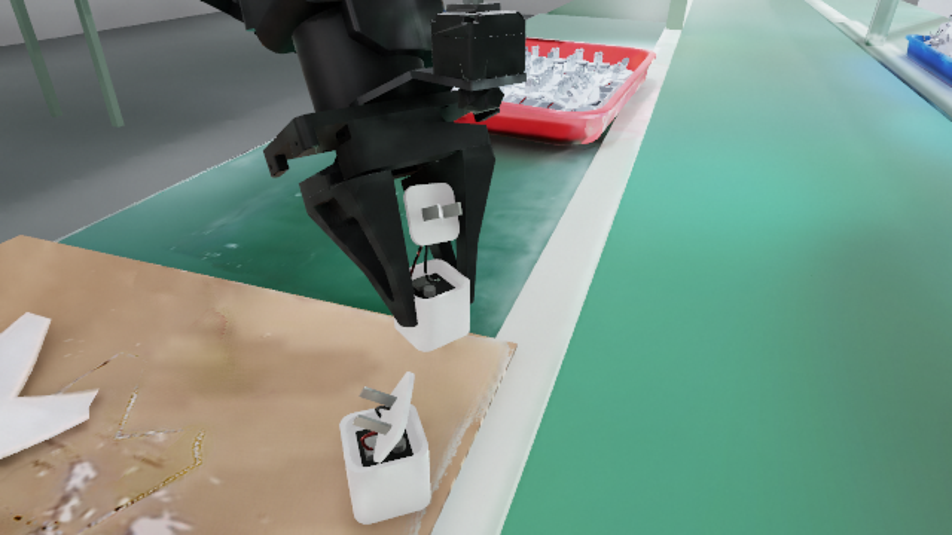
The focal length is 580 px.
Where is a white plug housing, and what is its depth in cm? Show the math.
Position in the image: (445, 305)
Opposite edges: (432, 184), (432, 350)
Apparent size = 350 - 184 = 166 px
Physical size ≈ 8.1 cm
Depth = focal length × physical size / apparent size = 580 × 8.1 / 166 = 28.3 cm
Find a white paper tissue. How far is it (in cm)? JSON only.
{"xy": [26, 347], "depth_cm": 31.1}
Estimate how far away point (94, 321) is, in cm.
34.4
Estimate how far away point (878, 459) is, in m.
0.279
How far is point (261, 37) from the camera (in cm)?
27.6
